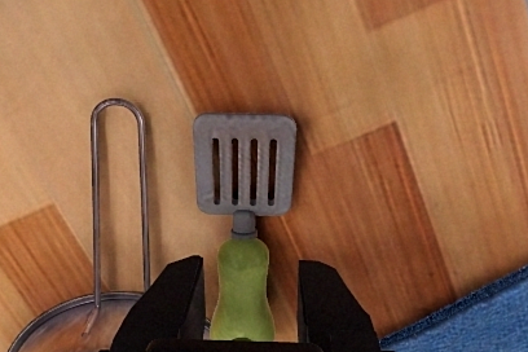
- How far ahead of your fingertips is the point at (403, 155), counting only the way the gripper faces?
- 0.025 metres.
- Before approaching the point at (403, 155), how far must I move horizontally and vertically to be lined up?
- Right: 0.052 metres, up: 0.036 metres.
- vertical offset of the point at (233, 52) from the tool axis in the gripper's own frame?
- Up: 0.071 metres.
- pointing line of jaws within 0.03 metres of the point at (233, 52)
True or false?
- False.
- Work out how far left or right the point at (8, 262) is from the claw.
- Left: 0.090 metres.
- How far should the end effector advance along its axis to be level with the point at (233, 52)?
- 0.023 metres.
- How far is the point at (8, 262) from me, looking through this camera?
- 0.160 metres.
